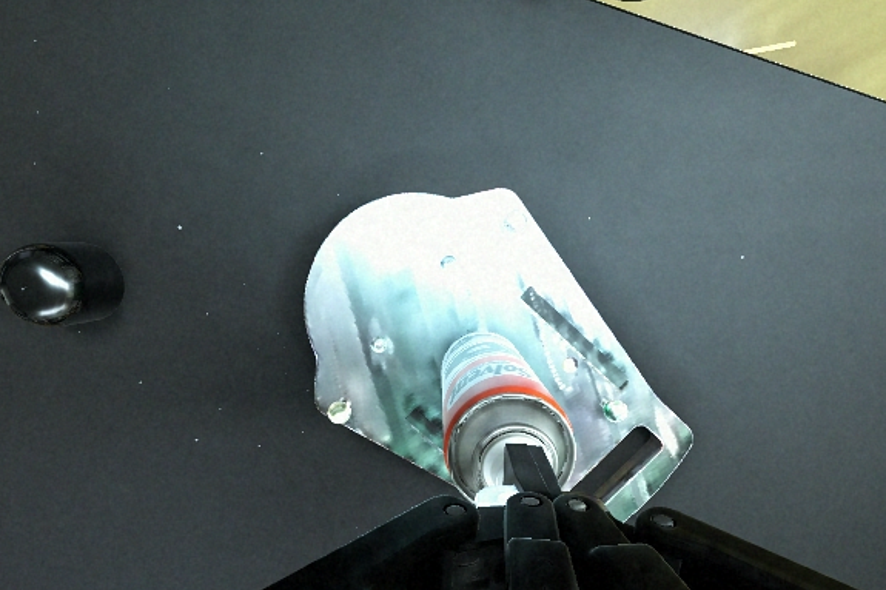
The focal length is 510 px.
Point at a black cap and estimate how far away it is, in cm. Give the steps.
Pixel: (62, 299)
Edge pixels: (60, 241), (60, 326)
Span in the image = 326 - 241 = 85 px
Real span ≈ 5.2 cm
Depth = focal length · real span / span in the image = 510 · 5.2 / 85 = 31.2 cm
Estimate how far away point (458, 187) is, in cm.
33.2
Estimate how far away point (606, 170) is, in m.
0.330
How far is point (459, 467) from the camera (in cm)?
19.9
